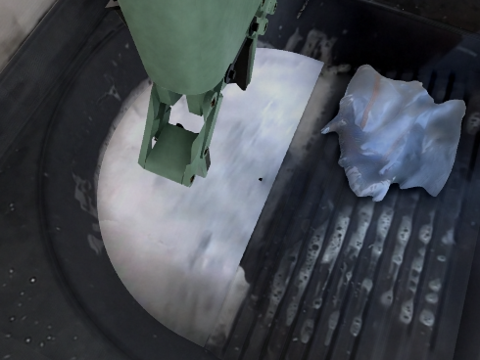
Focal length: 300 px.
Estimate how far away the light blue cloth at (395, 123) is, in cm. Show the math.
Real size ~ 14.6 cm
Edges: (371, 195), (409, 82)
Size in pixels = sqrt((409 - 371)**2 + (195 - 82)**2) = 119 px
Distance = focal length * real size / size in pixels = 300 * 14.6 / 119 = 36.8 cm
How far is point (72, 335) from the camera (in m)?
0.259
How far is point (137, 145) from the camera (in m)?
0.414
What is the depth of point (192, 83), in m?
0.131
